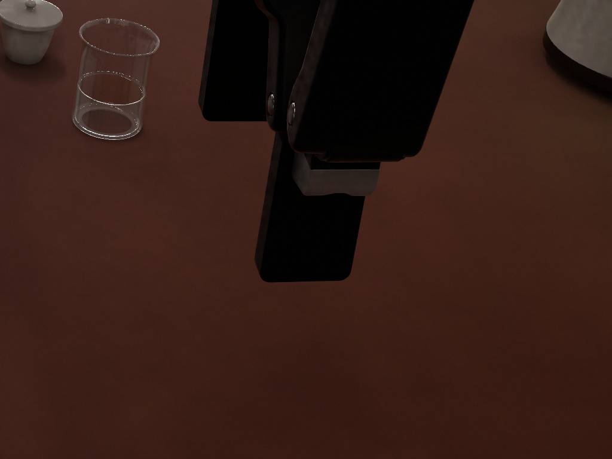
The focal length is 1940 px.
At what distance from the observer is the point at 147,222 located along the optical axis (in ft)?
4.37

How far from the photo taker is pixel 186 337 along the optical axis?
1223 mm

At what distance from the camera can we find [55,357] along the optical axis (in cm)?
117.9

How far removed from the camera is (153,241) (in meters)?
1.31

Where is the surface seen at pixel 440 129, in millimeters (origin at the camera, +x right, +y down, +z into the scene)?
(106, -78, 1530)

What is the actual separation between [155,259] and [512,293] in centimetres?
24.8

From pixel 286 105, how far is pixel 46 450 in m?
0.72

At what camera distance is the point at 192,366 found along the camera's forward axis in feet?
3.93

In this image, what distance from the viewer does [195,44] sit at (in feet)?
5.18

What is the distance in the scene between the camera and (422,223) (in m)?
1.40

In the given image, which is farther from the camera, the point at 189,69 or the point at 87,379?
the point at 189,69

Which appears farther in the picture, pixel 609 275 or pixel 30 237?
pixel 609 275

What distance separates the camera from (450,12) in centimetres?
37.6

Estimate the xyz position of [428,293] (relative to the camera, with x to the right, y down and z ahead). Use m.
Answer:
(0.083, 0.043, 1.320)

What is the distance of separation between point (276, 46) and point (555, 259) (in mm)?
997

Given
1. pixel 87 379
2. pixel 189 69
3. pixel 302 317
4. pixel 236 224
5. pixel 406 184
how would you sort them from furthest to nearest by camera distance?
1. pixel 189 69
2. pixel 406 184
3. pixel 236 224
4. pixel 302 317
5. pixel 87 379

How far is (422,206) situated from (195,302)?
23.5 cm
